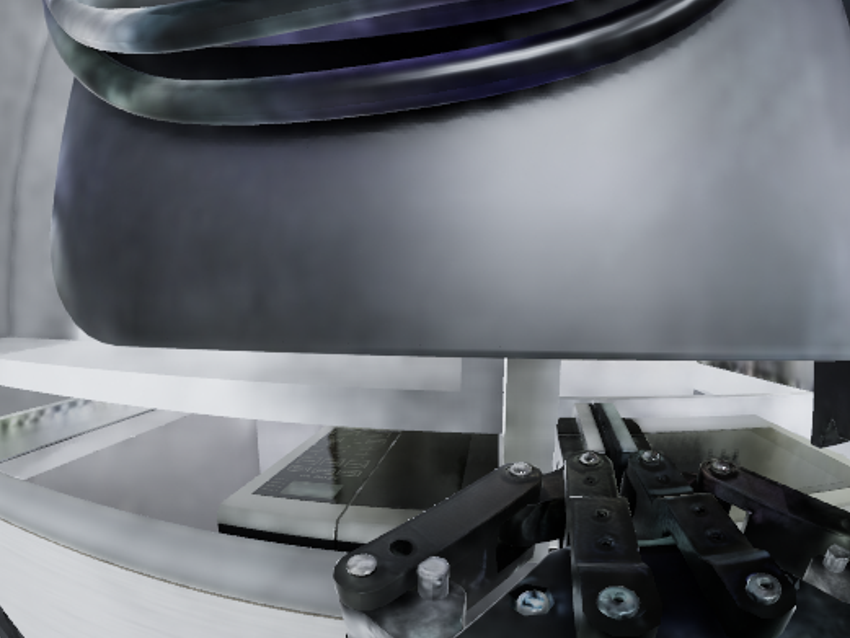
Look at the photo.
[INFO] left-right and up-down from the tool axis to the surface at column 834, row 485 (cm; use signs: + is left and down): (-23, +12)
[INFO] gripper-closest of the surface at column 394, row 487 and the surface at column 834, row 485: surface at column 394, row 487
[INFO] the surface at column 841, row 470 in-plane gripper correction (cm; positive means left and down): (-26, +12)
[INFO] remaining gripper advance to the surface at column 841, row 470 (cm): 14
